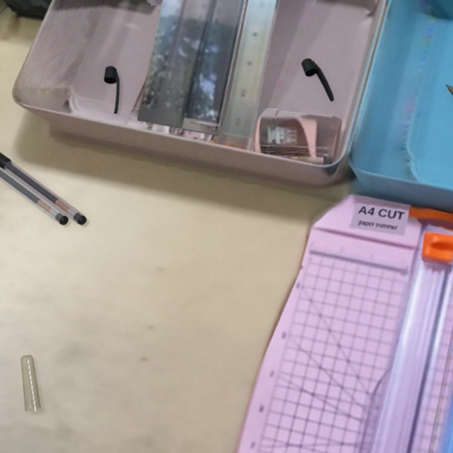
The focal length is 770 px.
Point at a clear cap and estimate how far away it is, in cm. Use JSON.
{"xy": [28, 395], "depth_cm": 63.1}
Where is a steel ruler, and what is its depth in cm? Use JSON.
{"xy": [254, 75], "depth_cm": 70.5}
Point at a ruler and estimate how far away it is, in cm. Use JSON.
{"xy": [216, 56], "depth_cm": 70.6}
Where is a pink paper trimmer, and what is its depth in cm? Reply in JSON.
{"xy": [334, 396], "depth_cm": 61.4}
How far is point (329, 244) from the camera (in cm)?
66.0
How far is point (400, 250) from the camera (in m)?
0.651
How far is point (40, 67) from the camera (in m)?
0.701
